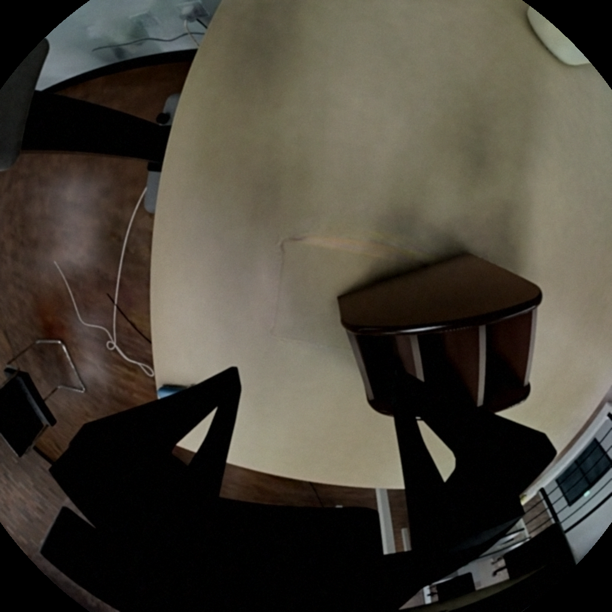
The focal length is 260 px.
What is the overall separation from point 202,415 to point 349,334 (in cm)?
15.6

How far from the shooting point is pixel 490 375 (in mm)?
197

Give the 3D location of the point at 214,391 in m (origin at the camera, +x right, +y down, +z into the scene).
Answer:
(-0.033, 0.031, 0.086)

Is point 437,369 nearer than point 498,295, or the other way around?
point 498,295

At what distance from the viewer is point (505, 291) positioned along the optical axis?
0.15 m

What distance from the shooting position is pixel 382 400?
23.5 cm

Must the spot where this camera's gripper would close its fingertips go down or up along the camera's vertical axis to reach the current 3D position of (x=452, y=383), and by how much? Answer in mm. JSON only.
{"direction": "down", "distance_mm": 40}

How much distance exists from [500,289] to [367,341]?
15.4cm

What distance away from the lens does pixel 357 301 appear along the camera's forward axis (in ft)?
0.77

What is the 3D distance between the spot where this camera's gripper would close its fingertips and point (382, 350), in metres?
0.18

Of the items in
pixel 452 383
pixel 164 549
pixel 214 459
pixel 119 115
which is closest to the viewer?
pixel 164 549

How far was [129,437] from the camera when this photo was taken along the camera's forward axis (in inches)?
1.72

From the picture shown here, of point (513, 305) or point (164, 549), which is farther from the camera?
point (513, 305)

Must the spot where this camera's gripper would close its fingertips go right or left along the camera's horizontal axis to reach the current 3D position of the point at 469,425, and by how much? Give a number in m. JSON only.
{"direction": "right", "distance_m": 0.037}

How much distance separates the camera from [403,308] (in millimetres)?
189

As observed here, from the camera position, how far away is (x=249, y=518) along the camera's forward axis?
31 mm

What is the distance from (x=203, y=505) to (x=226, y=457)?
69 millimetres

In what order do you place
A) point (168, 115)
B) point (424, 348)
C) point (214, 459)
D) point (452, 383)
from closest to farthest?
point (214, 459), point (452, 383), point (424, 348), point (168, 115)

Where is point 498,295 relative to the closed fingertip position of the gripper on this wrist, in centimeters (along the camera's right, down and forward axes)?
(13.2, -4.1, 3.3)

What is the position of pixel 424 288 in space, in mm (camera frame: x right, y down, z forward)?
(101, -15, 205)

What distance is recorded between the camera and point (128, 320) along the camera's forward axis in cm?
119.0

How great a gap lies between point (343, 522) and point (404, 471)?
72 mm

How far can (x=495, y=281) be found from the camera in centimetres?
16.5

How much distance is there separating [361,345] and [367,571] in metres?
0.26

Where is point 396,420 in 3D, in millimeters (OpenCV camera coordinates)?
(40, 50, 100)

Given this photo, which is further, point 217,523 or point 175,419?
point 175,419

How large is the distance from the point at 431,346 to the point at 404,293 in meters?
0.10
